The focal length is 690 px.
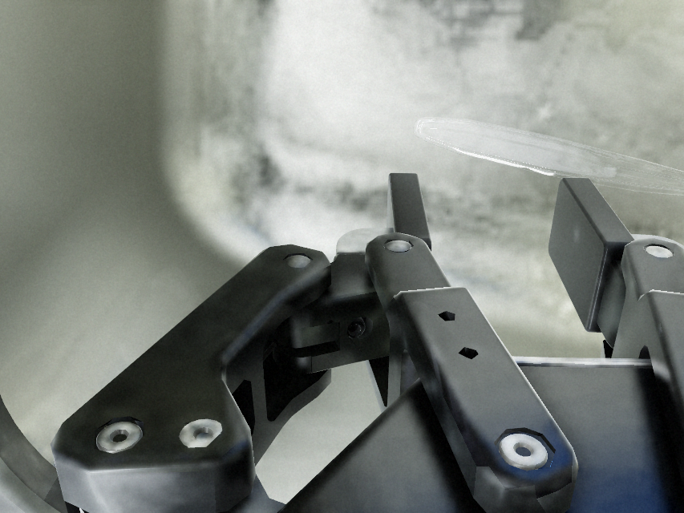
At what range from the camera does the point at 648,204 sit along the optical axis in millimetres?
251

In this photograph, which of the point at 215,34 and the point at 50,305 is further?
the point at 215,34

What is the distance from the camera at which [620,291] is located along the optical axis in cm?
13.0

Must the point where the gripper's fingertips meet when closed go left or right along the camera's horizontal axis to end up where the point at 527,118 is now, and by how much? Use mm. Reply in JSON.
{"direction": "right", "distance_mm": 29}

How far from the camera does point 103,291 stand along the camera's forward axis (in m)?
0.196

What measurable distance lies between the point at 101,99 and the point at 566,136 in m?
0.155

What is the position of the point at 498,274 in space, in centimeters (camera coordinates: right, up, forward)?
(5.9, -0.7, 25.9)

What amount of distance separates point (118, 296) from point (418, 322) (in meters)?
0.128

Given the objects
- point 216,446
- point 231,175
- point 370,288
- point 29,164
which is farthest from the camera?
point 231,175

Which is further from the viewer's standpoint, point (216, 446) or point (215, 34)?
point (215, 34)

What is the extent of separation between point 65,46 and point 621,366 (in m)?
0.137

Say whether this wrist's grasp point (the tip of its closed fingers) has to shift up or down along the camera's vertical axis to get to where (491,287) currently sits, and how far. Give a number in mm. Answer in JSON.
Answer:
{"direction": "down", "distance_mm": 23}

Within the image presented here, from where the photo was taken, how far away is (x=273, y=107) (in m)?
0.248

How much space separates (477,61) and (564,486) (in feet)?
0.608

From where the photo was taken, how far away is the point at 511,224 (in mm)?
259

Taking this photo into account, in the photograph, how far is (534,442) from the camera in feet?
0.251

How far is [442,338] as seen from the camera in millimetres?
94

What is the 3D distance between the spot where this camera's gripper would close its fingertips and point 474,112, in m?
0.080

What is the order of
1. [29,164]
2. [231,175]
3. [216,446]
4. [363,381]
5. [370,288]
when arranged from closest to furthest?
1. [216,446]
2. [370,288]
3. [29,164]
4. [363,381]
5. [231,175]

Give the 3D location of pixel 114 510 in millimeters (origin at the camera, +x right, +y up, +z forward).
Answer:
(-27, -30, 82)

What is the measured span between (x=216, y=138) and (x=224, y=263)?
4.5 cm

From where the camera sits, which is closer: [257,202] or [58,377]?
[58,377]

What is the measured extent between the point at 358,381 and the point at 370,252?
0.098 m

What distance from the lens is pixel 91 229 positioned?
0.634 ft

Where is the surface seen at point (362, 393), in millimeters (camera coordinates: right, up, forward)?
(6, -42, 210)

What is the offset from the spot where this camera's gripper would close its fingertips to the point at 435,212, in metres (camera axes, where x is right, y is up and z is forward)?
(0.000, 0.006, 0.087)

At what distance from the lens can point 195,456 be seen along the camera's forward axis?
0.266 feet
